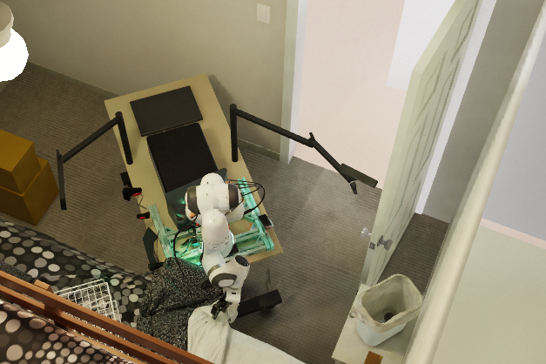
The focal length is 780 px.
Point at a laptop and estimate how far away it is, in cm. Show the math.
Location: (152, 111)
Edges: (135, 119), (196, 102)
Span in pixels = sqrt((196 - 135)**2 + (119 - 102)**2) = 63 px
Physical span ~ 33.7 cm
Distance = focal length * physical span / span in pixels = 780 * 33.7 / 63 = 417.2 cm
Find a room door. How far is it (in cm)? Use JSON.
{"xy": [452, 35], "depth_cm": 291.3}
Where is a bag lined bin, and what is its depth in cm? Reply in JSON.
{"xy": [374, 307], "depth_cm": 354.7}
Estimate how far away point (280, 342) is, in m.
4.260
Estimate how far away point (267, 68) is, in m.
4.252
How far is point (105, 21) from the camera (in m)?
4.526
